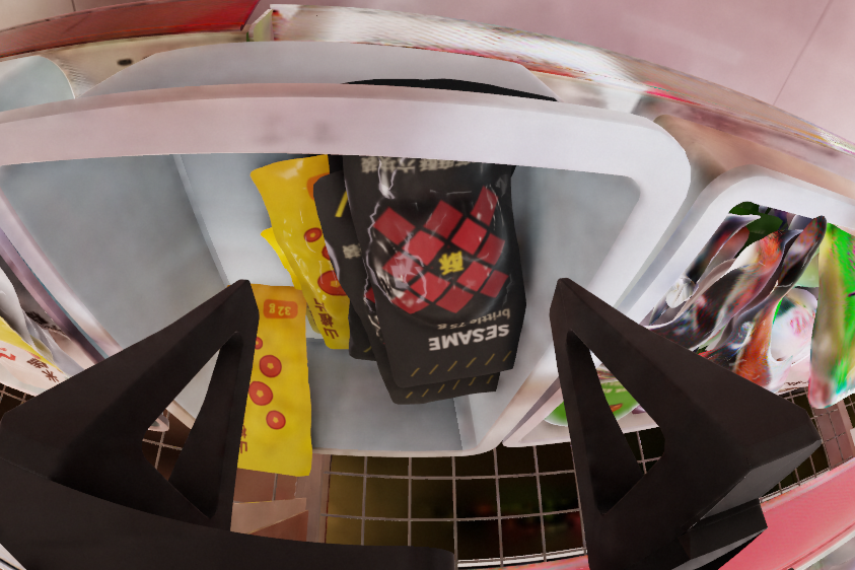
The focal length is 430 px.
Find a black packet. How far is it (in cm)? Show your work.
Location: (471, 255)
Endpoints: (367, 271), (520, 255)
Apparent span = √((520 - 367)² + (271 - 255)²) = 154 px
True span ≈ 7.9 cm
Depth = focal length × true span / apparent span = 430 × 7.9 / 154 = 22.1 cm
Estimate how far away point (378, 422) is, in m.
0.360
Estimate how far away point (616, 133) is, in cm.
10.8
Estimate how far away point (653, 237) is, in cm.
14.4
